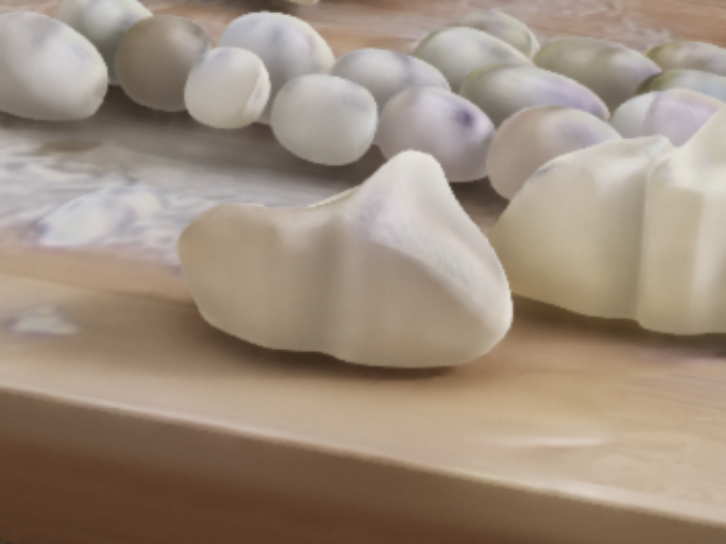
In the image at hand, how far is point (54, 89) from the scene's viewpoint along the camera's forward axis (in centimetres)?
72.9

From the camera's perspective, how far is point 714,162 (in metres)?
0.657

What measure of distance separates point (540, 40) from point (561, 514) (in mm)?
196

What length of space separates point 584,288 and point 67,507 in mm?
76

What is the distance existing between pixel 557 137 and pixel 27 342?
0.095 m

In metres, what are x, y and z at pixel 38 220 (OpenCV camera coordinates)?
(-0.043, -0.007, 0.692)

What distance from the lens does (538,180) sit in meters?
0.662

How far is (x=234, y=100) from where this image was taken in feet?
2.344

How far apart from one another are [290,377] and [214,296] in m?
0.017

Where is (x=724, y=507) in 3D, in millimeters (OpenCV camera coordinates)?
(42, 27, 608)

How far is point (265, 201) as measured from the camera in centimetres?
70.7

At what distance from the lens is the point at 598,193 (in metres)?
0.658

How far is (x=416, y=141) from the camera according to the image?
713 mm

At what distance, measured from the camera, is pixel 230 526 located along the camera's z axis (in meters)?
0.624

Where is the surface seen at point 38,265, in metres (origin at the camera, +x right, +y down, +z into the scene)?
(-0.042, -0.001, 0.674)

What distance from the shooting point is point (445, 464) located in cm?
61.5

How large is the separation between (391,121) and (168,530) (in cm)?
10.5
